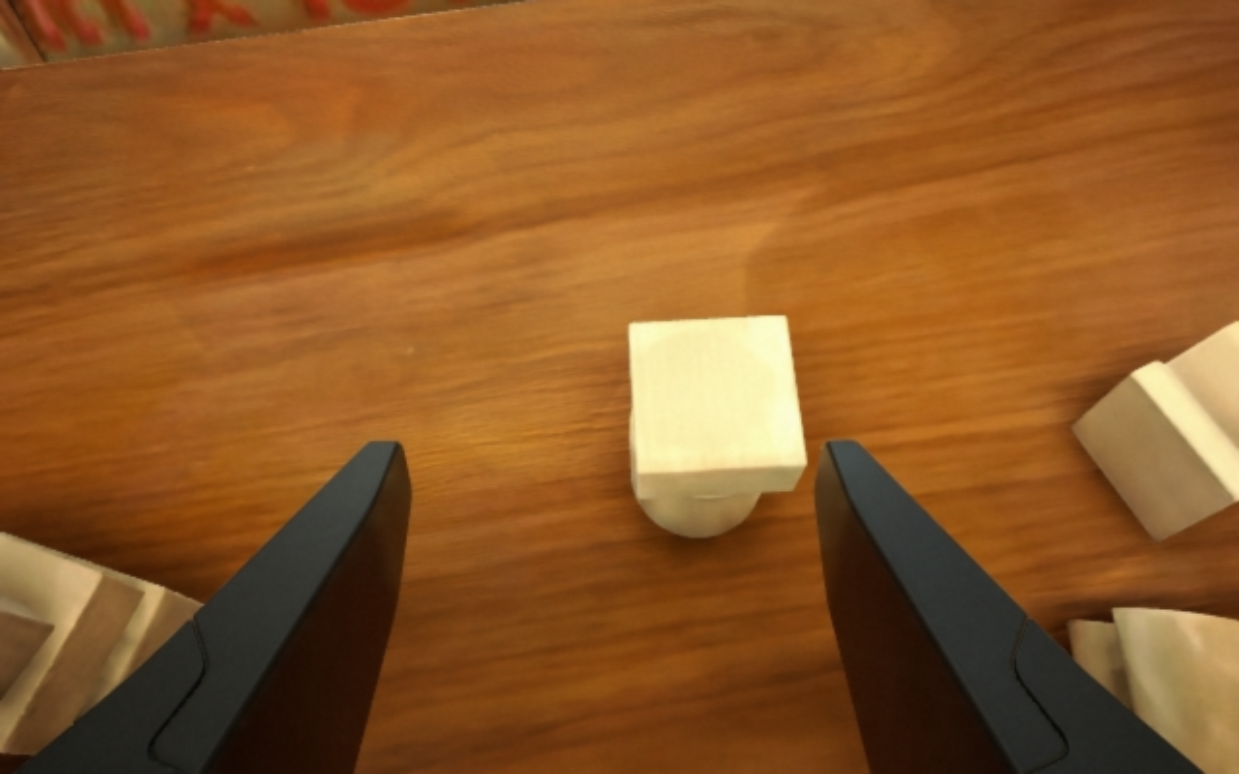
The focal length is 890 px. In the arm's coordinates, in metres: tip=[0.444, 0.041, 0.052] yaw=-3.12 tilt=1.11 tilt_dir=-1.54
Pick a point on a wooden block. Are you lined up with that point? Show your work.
Wooden block: at (734, 380)
Spot straight below the gripper: (621, 588)
Offset right in the image ≈ 0.021 m
Offset up in the image ≈ 0.027 m
Image right, in the arm's axes = (cos(yaw), sin(yaw)) = (cos(-3.12), sin(-3.12)) = (-1.000, -0.022)
Image up, in the arm's axes = (-sin(yaw), cos(yaw)) = (0.022, -1.000)
Move = offset right · image right + offset up · image up = 0.021 · (-1.000, -0.022) + 0.027 · (0.022, -1.000) = (-0.020, -0.027) m
Target = tip + move = (0.444, 0.041) + (-0.020, -0.027) = (0.424, 0.014) m
Length of the move = √((-0.020)² + (-0.027)²) = 0.034 m
Lined up (within 0.02 m)? 0.034 ≥ 0.02, so no
